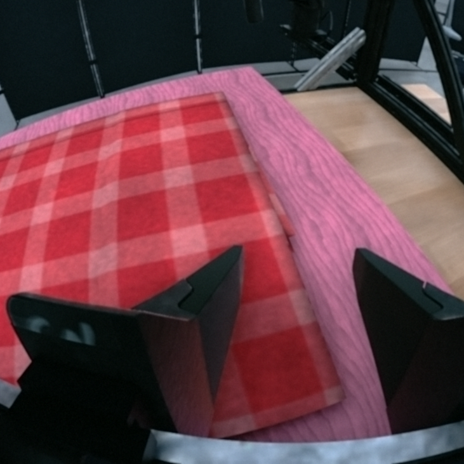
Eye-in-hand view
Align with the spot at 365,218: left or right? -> right
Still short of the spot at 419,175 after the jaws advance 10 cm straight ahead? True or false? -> True.
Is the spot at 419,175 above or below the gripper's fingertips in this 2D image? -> Above.
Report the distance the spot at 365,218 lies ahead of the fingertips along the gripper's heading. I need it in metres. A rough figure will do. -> 0.05
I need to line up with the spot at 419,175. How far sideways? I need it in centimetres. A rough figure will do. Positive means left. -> -17
